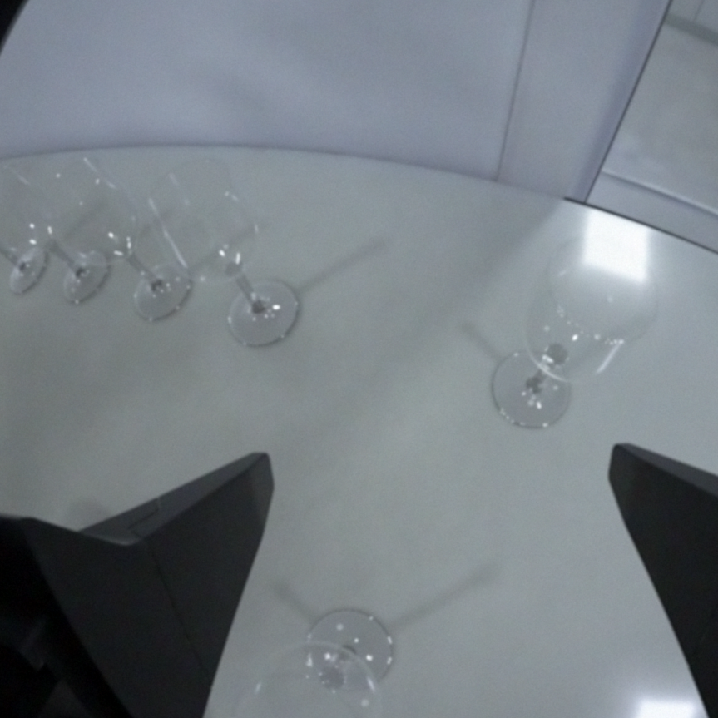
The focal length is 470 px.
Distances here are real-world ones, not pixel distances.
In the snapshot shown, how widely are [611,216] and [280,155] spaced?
0.30 metres

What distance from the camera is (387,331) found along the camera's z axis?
33.0cm

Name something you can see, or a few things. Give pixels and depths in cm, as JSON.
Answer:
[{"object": "clear wine glass", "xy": [292, 714], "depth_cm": 17.4}]

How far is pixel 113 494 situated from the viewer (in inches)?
12.26

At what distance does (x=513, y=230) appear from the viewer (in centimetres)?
35.2

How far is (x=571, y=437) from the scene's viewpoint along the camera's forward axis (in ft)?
0.94

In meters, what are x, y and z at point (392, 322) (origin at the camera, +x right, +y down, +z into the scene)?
(0.024, -0.026, 0.332)

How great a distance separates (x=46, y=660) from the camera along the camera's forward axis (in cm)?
4.1

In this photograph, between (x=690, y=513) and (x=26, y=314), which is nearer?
(x=690, y=513)

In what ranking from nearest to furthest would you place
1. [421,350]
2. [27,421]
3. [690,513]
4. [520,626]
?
[690,513] < [520,626] < [421,350] < [27,421]

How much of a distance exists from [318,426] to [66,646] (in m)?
0.27

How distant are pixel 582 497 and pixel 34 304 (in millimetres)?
515

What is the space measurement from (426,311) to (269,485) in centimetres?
24.2

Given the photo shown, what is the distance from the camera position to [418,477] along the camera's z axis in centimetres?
29.0

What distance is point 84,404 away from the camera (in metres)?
0.34

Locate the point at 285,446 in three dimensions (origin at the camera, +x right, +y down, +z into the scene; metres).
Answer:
(-0.050, 0.058, 0.308)

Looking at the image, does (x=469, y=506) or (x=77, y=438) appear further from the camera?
(x=77, y=438)

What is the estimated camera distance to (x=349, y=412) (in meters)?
0.31
